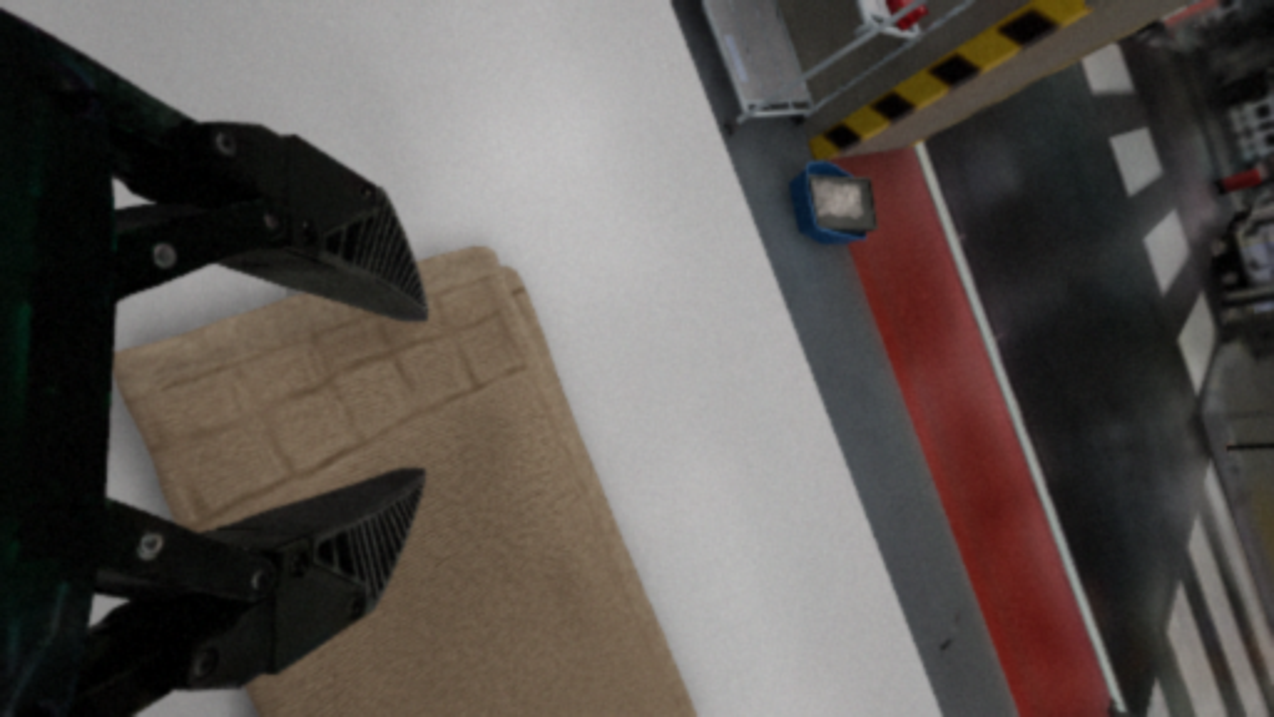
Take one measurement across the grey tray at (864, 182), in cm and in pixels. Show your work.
Real size ≈ 19.5 cm
Opposite edges: (843, 177), (843, 233)
Apparent size = 233 - 177 = 56 px
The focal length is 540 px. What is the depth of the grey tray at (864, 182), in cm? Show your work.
Depth = focal length · real size / apparent size = 540 · 19.5 / 56 = 188.0 cm
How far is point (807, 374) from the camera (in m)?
0.435
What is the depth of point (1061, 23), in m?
1.376
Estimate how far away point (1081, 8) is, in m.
1.331
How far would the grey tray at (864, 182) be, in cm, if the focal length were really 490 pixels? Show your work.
Depth = focal length · real size / apparent size = 490 · 19.5 / 56 = 170.6 cm
